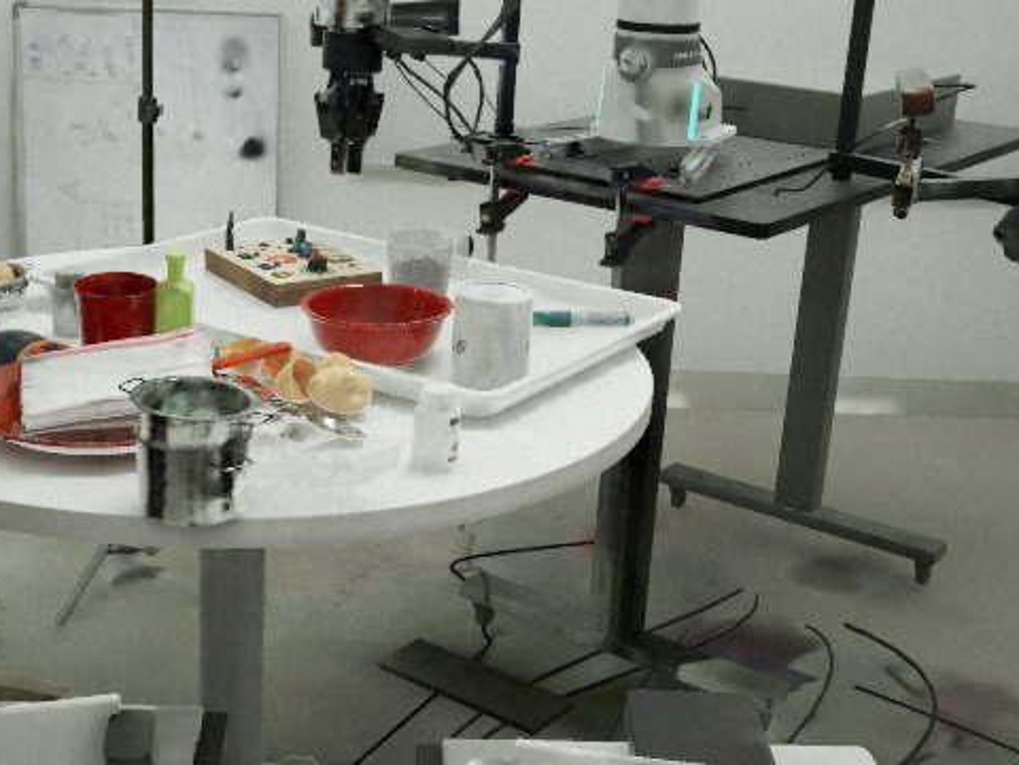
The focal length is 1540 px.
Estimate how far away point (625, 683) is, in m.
2.492
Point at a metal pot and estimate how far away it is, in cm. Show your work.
Pixel: (196, 421)
Edges: (137, 413), (267, 413)
Size in pixels = 267 - 137 = 130 px
True size ≈ 10.3 cm
Distance from the camera = focal length * true size / size in pixels = 1540 * 10.3 / 130 = 122.0 cm
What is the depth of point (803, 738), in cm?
236.0
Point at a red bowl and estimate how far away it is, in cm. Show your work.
Pixel: (330, 315)
Edges: (310, 325), (443, 325)
Size in pixels = 443 - 310 = 133 px
True size ≈ 14.0 cm
Distance from the camera = focal length * true size / size in pixels = 1540 * 14.0 / 133 = 162.1 cm
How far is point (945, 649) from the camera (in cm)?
265.7
